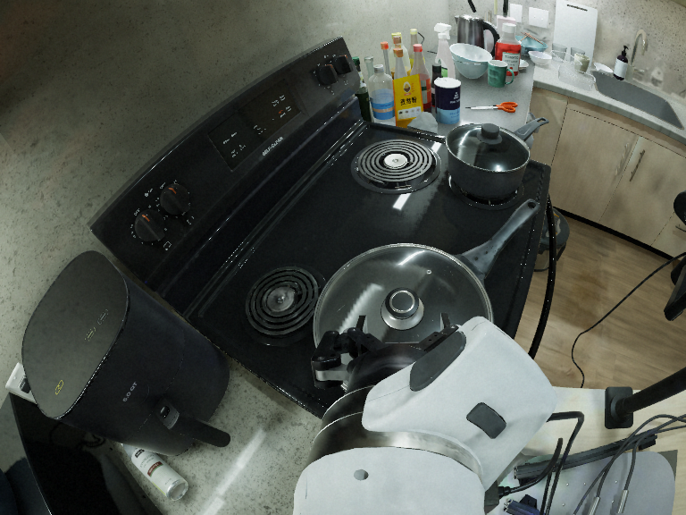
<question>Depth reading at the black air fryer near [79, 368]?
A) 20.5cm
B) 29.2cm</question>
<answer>B</answer>
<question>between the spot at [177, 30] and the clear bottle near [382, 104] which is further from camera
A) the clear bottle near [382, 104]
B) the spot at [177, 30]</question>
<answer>A</answer>
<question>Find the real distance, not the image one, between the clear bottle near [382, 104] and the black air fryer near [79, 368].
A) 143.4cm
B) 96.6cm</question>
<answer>B</answer>
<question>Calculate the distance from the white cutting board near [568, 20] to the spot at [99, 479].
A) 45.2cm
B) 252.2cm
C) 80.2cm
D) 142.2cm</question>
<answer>B</answer>
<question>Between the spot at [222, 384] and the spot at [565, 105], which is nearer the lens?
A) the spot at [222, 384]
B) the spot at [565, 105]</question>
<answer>A</answer>
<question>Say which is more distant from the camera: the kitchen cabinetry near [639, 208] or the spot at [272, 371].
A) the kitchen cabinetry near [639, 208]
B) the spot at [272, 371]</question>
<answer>A</answer>
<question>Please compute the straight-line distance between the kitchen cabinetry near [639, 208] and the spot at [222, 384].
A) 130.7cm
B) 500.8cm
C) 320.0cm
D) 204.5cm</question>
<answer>D</answer>
